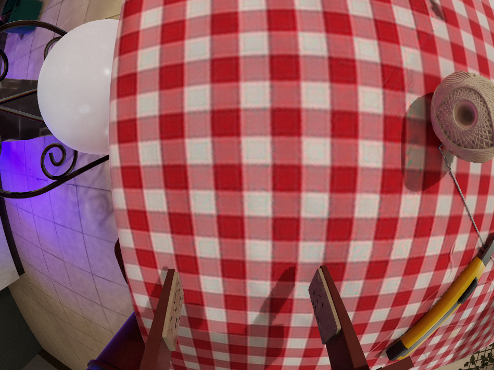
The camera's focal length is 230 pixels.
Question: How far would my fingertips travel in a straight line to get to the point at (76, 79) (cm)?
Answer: Around 24.0 cm.

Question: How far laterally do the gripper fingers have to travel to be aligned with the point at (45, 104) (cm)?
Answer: 22.8 cm left.

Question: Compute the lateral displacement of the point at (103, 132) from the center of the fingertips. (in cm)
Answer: 15.1 cm left.

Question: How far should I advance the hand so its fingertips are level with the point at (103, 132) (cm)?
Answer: Around 14.7 cm.

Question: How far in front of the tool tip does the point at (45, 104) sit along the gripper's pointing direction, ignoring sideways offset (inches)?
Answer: Around 5.5 in.

